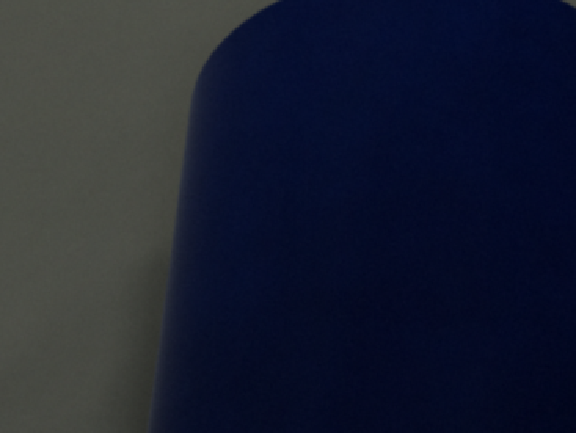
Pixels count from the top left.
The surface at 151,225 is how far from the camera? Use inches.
Roughly 5.7 inches from the viewpoint.
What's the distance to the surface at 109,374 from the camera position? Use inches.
Depth: 5.2 inches.
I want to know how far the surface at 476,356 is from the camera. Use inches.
About 3.0 inches.
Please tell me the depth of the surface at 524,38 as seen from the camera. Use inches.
3.8 inches.
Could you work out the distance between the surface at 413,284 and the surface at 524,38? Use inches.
Best guess: 1.1 inches.
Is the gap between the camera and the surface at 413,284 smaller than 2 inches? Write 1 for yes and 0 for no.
0
